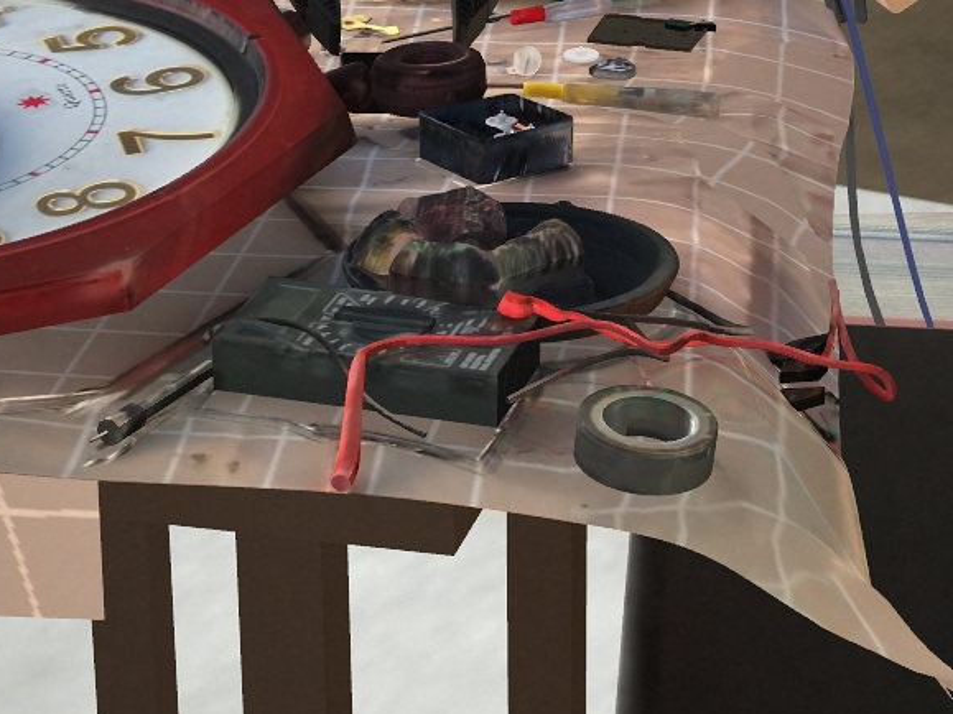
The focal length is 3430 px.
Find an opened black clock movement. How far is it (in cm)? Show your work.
Pixel: (507, 129)
Edges: (419, 154), (572, 123)
Span in pixels = √((572 - 419)² + (154 - 123)²) = 156 px
True span ≈ 7.8 cm
Distance = focal length · true span / span in pixels = 3430 · 7.8 / 156 = 171.5 cm
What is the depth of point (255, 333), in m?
1.434
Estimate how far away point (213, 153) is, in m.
1.547
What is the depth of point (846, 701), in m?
1.632
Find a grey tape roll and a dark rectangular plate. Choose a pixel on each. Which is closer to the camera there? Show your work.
Grey tape roll: pixel (646, 464), depth ≈ 136.6 cm
Dark rectangular plate: pixel (670, 33), depth ≈ 189.3 cm
Comparison: 136.6 < 189.3
Answer: grey tape roll
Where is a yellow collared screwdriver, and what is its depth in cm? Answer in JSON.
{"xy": [674, 101], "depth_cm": 178.0}
